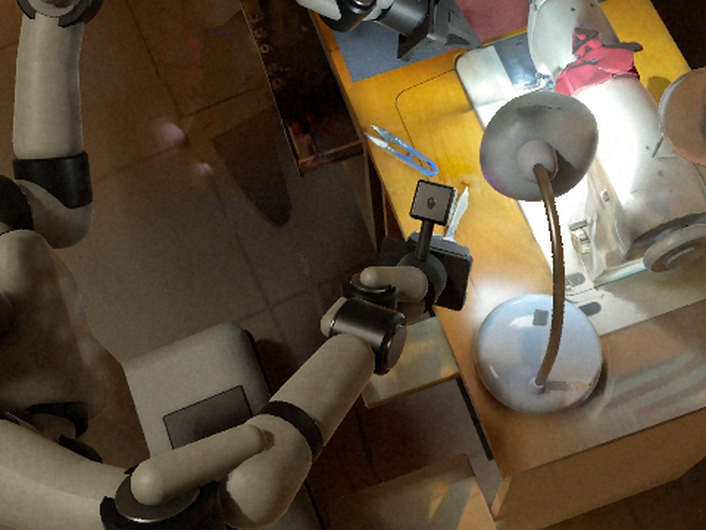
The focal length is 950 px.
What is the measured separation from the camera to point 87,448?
0.964 metres

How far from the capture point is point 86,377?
0.952m

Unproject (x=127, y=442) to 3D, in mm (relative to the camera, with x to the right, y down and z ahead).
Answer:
(-281, 221, 1185)

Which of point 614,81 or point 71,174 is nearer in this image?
point 614,81

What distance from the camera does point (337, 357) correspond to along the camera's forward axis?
85.5 cm

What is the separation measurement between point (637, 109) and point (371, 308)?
357 mm

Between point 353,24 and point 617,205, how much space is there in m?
0.375

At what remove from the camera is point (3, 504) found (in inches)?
29.25

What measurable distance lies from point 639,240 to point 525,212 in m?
0.215

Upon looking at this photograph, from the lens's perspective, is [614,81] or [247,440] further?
[614,81]

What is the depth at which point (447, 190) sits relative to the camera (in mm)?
1001

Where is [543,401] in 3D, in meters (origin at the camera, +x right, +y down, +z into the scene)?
(0.210, 0.150, 1.052)

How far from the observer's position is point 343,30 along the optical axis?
1.126 metres

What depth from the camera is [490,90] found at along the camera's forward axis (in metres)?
1.242

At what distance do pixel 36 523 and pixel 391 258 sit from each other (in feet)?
1.583

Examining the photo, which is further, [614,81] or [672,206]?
[614,81]

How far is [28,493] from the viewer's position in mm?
733
